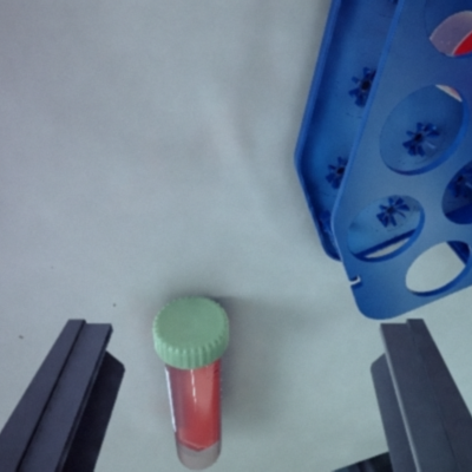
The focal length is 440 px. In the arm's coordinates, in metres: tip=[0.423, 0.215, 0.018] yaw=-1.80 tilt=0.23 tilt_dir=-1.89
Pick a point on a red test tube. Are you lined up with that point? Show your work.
Red test tube: at (197, 427)
Spot straight below the gripper: (219, 210)
Error right in the image ≈ -0.023 m
Error up in the image ≈ -0.114 m
Image right, in the arm's axes = (cos(yaw), sin(yaw)) = (cos(-1.80), sin(-1.80)) = (-0.227, -0.974)
Image up, in the arm's axes = (-sin(yaw), cos(yaw)) = (0.974, -0.227)
Move = error right * image right + error up * image up = -0.023 * (-0.227, -0.974) + (-0.114) * (0.974, -0.227) = (-0.106, 0.048) m
Target = tip + move = (0.423, 0.215) + (-0.106, 0.048) = (0.317, 0.263) m
Length of the move = sqrt((-0.106)^2 + 0.048^2) = 0.116 m
Lined up (within 0.02 m)? 0.116 >= 0.02, so no
